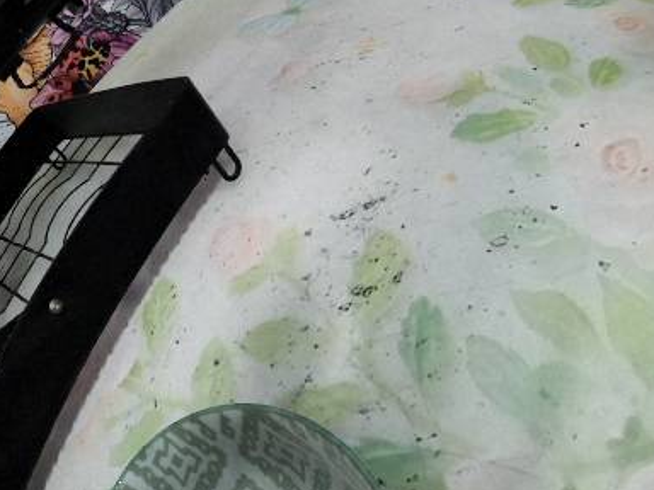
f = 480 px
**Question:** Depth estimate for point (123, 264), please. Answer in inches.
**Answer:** About 10.1 in.

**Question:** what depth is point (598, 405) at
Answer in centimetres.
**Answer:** Estimated at 15.6 cm.

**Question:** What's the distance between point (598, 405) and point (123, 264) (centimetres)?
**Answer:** 24.5 cm

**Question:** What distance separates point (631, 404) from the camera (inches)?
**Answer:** It's about 5.9 in away.

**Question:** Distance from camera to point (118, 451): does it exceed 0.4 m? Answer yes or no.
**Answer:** No.

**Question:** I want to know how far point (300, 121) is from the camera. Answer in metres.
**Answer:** Point (300, 121) sits about 0.334 m away.

